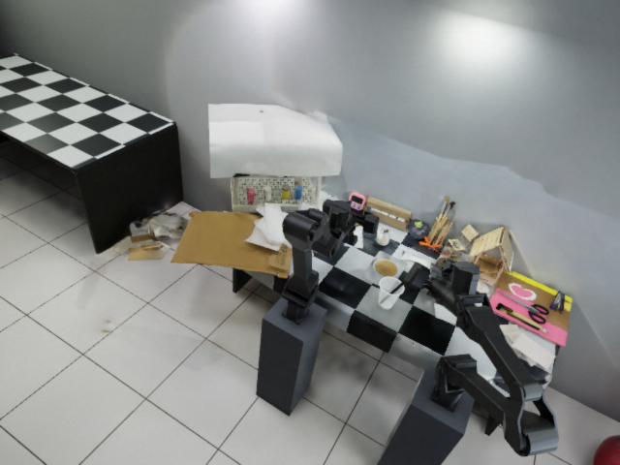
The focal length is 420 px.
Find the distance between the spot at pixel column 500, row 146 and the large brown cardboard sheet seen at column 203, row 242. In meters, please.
Roughly 1.01 m
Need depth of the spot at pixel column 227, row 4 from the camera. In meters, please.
Roughly 1.55 m
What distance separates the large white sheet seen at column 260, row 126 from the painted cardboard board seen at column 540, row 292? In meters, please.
Roughly 1.12 m
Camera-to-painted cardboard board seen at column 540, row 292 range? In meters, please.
Roughly 1.44 m
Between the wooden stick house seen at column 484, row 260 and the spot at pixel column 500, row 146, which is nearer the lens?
The spot at pixel column 500, row 146
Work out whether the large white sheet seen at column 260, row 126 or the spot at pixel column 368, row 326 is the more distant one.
The large white sheet seen at column 260, row 126
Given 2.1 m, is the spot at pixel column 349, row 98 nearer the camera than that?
Yes
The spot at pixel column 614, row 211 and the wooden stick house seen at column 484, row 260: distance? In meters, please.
Roughly 0.42 m
